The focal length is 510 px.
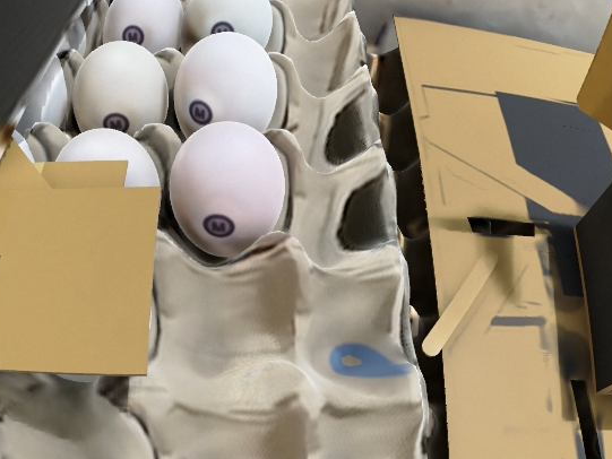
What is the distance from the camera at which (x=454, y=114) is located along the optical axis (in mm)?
276

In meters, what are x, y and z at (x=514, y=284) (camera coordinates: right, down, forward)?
(0.096, 0.026, 0.222)

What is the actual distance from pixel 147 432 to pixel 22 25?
137mm

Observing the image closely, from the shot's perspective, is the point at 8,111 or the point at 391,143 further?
the point at 391,143

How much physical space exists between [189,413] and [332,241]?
0.325 ft

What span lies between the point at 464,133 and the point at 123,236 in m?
0.201

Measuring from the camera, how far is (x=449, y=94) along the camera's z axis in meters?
0.285

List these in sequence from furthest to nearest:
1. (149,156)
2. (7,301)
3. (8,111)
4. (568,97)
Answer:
(568,97), (149,156), (8,111), (7,301)

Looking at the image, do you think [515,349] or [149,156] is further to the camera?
[515,349]

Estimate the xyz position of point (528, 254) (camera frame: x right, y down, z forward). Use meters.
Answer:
(0.108, 0.013, 0.232)

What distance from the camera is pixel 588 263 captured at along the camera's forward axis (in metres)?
0.222

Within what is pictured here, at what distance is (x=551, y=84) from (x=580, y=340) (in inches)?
7.04

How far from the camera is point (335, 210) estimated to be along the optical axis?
215 mm

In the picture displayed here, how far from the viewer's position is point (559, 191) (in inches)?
10.02

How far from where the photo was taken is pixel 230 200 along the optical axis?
161mm

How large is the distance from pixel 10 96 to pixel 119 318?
3.45 inches

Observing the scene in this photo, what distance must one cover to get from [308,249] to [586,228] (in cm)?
13.9

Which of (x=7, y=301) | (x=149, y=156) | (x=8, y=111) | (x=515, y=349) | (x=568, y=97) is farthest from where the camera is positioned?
(x=568, y=97)

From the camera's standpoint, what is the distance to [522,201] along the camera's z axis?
0.248m

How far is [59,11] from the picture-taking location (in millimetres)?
168

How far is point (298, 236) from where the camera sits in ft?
0.688

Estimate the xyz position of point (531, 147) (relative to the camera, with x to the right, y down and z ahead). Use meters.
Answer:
(0.128, -0.046, 0.269)

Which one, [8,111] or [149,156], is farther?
[149,156]
